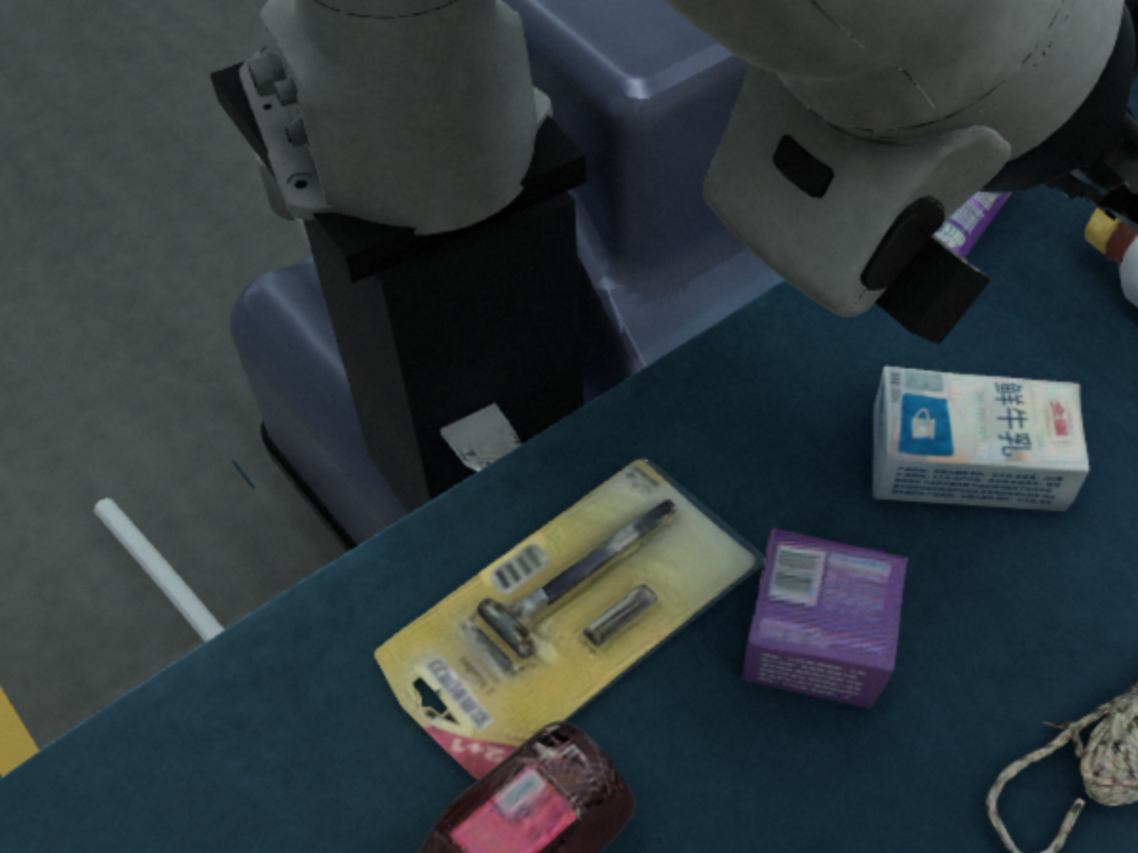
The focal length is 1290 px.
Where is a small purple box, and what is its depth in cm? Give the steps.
Position in the image: (817, 641)
Endpoints: (811, 694), (844, 543)
Size in pixels = √((844 − 811)² + (694 − 543)²) = 155 px
Actual size ≈ 7.7 cm
Distance = focal length × actual size / size in pixels = 1290 × 7.7 / 155 = 64.1 cm
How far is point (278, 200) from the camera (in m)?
1.115
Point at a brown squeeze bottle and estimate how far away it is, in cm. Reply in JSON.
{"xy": [551, 833], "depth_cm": 55.7}
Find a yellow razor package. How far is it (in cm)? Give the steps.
Position in the image: (635, 549)
Endpoints: (418, 723), (710, 509)
Size in pixels = √((710 − 418)² + (723 − 509)²) = 362 px
Actual size ≈ 19.5 cm
Distance = focal length × actual size / size in pixels = 1290 × 19.5 / 362 = 69.5 cm
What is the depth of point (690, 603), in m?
0.675
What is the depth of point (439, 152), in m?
0.764
